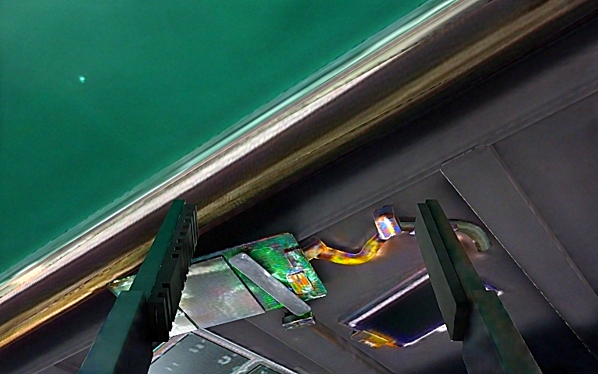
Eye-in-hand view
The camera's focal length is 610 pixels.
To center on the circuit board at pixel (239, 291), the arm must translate left.
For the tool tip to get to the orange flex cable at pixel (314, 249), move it 5 mm to the right, 51 mm down and 64 mm forward.
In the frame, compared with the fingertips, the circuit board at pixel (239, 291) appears lower.
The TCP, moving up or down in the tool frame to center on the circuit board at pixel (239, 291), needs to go 75 mm down.
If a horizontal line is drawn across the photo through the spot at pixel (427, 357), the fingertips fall above it.
